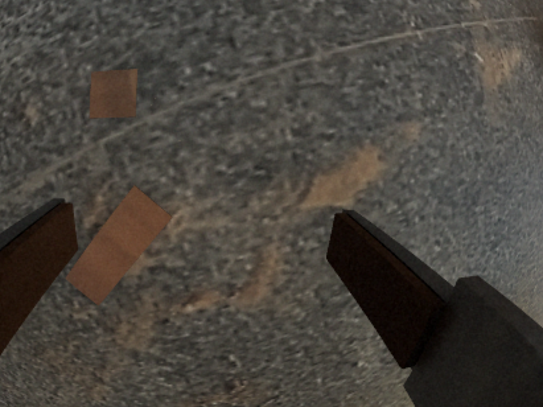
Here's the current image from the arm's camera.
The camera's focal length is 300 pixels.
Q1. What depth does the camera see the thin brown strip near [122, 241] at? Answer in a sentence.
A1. The camera sees the thin brown strip near [122, 241] at a depth of 0.170 meters.

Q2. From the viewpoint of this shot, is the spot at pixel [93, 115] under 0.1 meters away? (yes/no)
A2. no

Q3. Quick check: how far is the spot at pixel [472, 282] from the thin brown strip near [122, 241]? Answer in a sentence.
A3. The distance from the spot at pixel [472, 282] to the thin brown strip near [122, 241] is 0.181 meters.

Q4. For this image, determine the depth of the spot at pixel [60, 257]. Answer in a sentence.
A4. In this image, the depth of the spot at pixel [60, 257] is roughly 0.062 meters.

